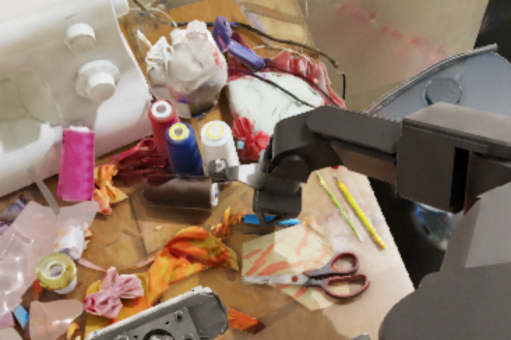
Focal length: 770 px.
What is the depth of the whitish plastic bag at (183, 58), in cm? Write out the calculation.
Physical size ≈ 14.8 cm
Opposite edges: (176, 27), (197, 116)
Size in pixels = √((197 − 176)² + (116 − 27)²) = 91 px
Distance = focal length × physical size ÷ size in pixels = 770 × 14.8 ÷ 91 = 125.2 cm
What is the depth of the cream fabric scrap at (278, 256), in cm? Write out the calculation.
Physical size ≈ 12.8 cm
Opposite edges: (241, 272), (318, 241)
Size in pixels = √((318 − 241)² + (272 − 241)²) = 83 px
Distance = focal length × physical size ÷ size in pixels = 770 × 12.8 ÷ 83 = 118.7 cm
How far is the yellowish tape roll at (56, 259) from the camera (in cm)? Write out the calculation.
Physical size ≈ 5.7 cm
Opposite edges: (42, 285), (69, 257)
Size in pixels = √((69 − 42)² + (285 − 257)²) = 39 px
Distance = focal length × physical size ÷ size in pixels = 770 × 5.7 ÷ 39 = 112.5 cm
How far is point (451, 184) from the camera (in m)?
0.854
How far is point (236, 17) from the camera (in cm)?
137.2
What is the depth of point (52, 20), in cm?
105.2
